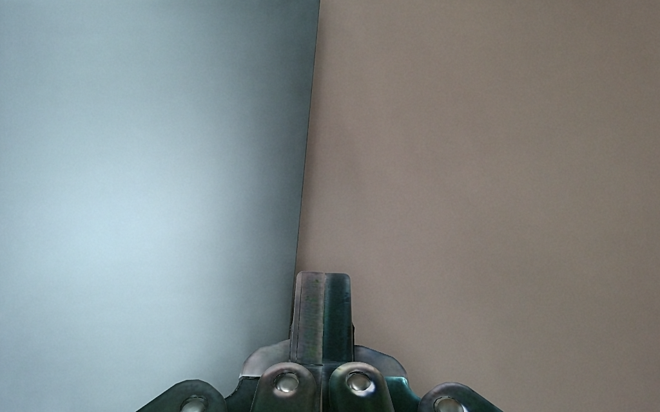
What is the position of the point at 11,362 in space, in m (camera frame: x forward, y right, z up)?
(0.145, -0.101, -0.050)

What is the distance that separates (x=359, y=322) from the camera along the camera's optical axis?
18.6 centimetres

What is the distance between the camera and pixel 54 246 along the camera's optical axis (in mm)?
158

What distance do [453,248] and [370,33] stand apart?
11.6 centimetres

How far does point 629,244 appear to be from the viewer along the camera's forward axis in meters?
0.194

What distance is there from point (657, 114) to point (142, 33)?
235mm

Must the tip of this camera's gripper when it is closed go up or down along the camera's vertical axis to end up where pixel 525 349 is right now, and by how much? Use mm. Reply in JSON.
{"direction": "down", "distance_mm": 27}

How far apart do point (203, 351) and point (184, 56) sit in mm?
120

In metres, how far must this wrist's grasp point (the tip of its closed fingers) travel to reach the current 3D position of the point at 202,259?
0.058

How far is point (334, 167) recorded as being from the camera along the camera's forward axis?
0.208m

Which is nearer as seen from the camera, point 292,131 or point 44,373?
point 44,373

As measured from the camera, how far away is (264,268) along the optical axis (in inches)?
6.93

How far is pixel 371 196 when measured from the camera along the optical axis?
0.203 metres

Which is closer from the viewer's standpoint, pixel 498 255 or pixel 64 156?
pixel 64 156

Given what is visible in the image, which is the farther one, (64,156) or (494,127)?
(494,127)

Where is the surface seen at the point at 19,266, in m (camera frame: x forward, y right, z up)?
(0.153, -0.104, -0.020)

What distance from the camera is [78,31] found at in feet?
0.599

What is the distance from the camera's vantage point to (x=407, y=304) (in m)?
0.188

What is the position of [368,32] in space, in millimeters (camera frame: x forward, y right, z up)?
(231, 19, 88)

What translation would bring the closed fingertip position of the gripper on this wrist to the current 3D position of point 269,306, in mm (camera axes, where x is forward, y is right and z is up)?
(35, -23, -8)

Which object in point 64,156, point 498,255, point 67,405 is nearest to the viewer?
point 67,405

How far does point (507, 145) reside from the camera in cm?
21.0

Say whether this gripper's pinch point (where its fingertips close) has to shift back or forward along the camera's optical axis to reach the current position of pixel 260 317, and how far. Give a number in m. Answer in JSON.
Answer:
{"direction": "forward", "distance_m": 0.033}

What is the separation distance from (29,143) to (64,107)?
18 millimetres

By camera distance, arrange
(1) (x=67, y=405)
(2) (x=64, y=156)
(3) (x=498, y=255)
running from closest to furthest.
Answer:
(1) (x=67, y=405) → (2) (x=64, y=156) → (3) (x=498, y=255)

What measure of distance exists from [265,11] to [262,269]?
12.0 centimetres

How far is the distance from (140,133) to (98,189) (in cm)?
2.7
